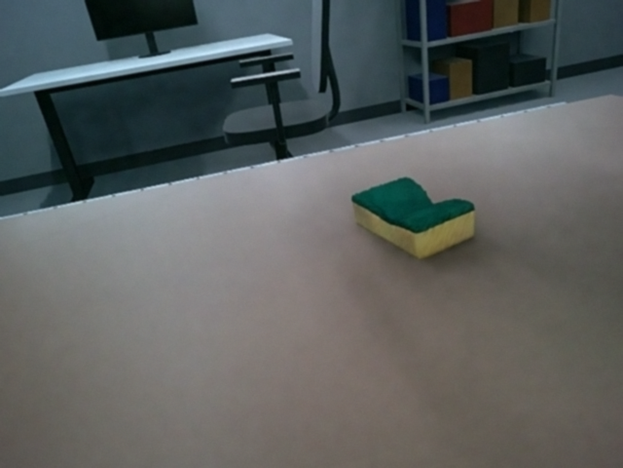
**Question:** depth of pixel (377,454)
**Answer:** Around 25.2 cm.

**Question:** Tell me how far into the scene pixel (118,413) sits, measured from the camera.
**Answer:** Around 30.5 cm.

**Question:** What's the distance between pixel (118,413) and pixel (377,454)?
**Answer:** Around 16.2 cm.

**Question:** Identify whichever of pixel (48,460) and pixel (247,278) lies farther from the camera.
**Answer:** Pixel (247,278).

**Question:** camera to pixel (313,421) distance pls
**Answer:** Around 27.7 cm.

**Question:** Depth estimate for pixel (205,294), please.
**Answer:** Around 41.5 cm.

**Question:** Is pixel (495,426) at less than 16 cm from the camera?
**Answer:** No.

